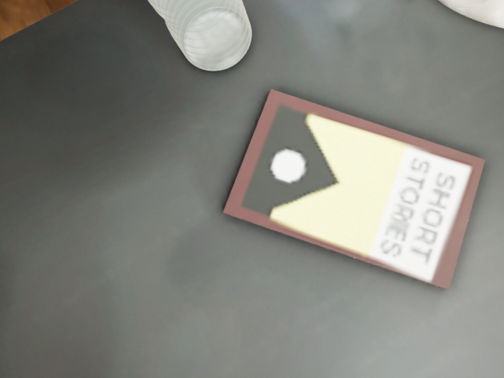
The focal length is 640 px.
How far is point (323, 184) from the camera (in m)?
0.504
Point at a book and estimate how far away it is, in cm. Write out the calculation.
Position in the image: (295, 145)
Opposite edges: (246, 151), (466, 225)
Apparent size = sqrt((466 - 246)^2 + (225 - 151)^2) = 232 px
True size: about 17.6 cm
Distance = focal length * true size / apparent size = 640 * 17.6 / 232 = 48.6 cm
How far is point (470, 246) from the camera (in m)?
0.487
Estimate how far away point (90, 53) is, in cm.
58.4
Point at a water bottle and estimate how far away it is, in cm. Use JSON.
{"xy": [214, 29], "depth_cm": 47.5}
